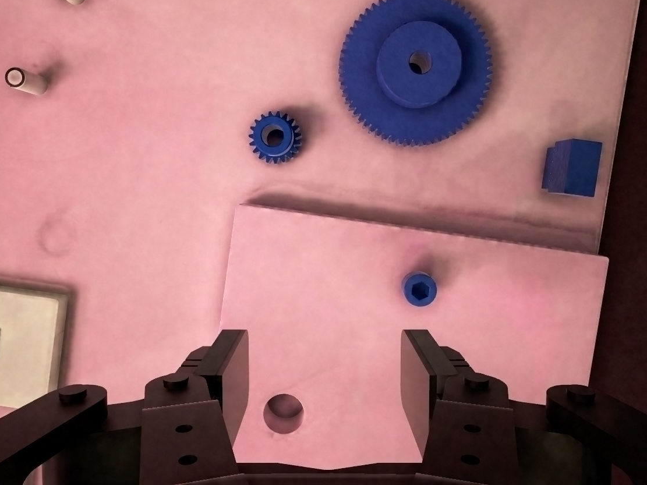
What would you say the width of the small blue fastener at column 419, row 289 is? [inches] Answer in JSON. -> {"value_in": 0.5}
